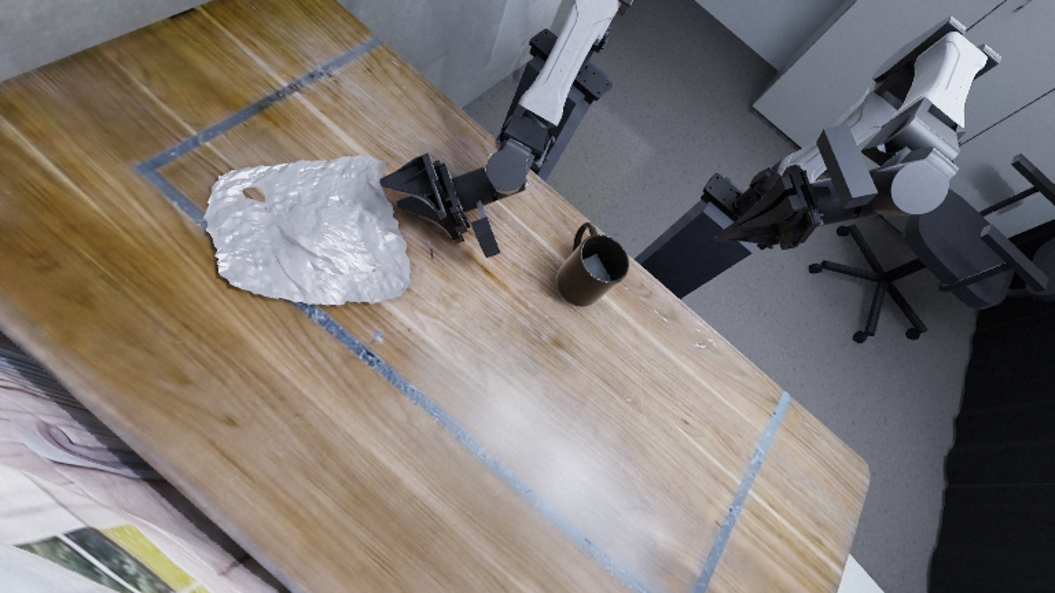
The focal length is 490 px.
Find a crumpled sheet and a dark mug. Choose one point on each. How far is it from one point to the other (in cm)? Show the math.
Crumpled sheet: pixel (301, 232), depth ≈ 73.0 cm
Dark mug: pixel (574, 279), depth ≈ 79.3 cm
Gap in the image plane ≈ 42.2 cm
Depth gap = 79.3 - 73.0 = 6.3 cm
Straight-line distance = sqrt(gap in the image plane^2 + depth gap^2) = sqrt(42.2^2 + 6.3^2) = 42.7 cm
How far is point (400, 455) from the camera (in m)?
0.67
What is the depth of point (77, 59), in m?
0.74
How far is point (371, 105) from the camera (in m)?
0.88
